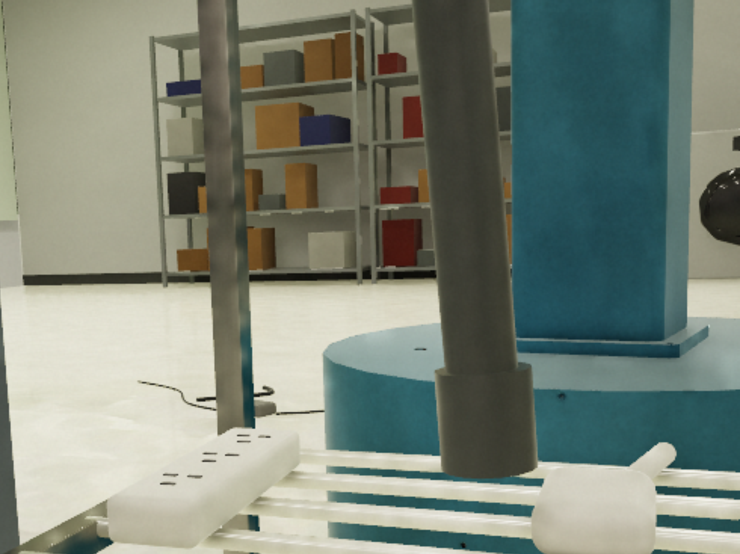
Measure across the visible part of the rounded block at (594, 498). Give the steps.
Real size ~ 5.9 cm
Opposite edges: (539, 493), (656, 504)
Size in pixels = sqrt((656 - 539)**2 + (504 - 493)**2) = 118 px
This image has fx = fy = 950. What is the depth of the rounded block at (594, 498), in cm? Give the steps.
Depth = focal length * real size / size in pixels = 950 * 5.9 / 118 = 47.5 cm
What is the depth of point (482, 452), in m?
0.46
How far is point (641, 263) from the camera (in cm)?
86.3
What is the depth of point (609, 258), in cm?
87.8
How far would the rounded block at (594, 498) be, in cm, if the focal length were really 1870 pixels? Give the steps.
Depth = focal length * real size / size in pixels = 1870 * 5.9 / 118 = 93.5 cm
